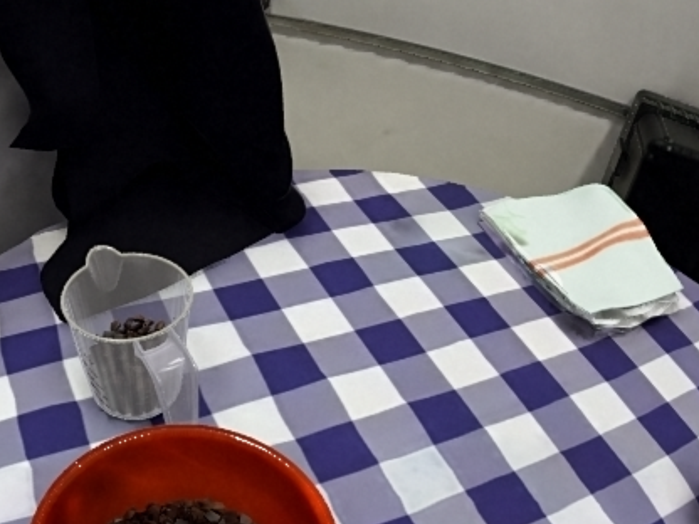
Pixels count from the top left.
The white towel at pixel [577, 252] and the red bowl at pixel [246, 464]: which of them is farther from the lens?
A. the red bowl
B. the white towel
B
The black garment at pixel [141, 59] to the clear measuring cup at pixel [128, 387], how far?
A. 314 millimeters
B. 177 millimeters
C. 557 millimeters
A
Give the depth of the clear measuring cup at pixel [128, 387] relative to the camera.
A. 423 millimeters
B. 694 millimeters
A
